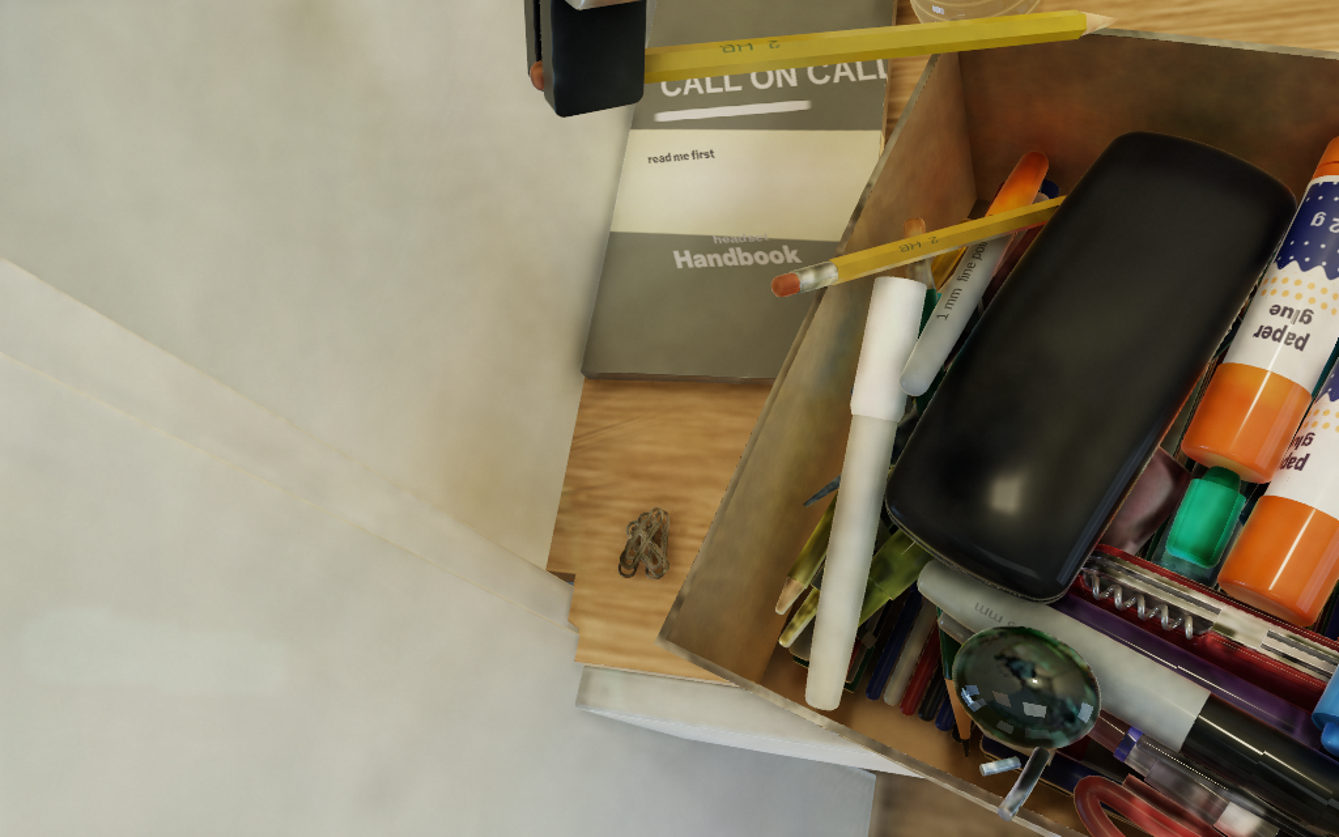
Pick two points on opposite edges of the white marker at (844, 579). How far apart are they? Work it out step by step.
True size: about 9.1 cm
Opposite edges: (820, 708), (875, 417)
Apparent size = sqrt((875 - 820)^2 + (708 - 417)^2) = 296 px
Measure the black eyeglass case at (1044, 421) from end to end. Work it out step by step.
True size: about 15.7 cm
Opposite edges: (953, 570), (1214, 146)
Apparent size = sqrt((1214 - 953)^2 + (570 - 146)^2) = 498 px
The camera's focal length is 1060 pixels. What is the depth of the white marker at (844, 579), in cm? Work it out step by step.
Depth = focal length * true size / apparent size = 1060 * 9.1 / 296 = 32.6 cm
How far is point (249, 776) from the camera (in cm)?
26.5
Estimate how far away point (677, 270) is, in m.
0.469
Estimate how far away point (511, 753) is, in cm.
38.5
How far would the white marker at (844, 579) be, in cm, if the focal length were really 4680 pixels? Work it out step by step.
Depth = focal length * true size / apparent size = 4680 * 9.1 / 296 = 143.9 cm
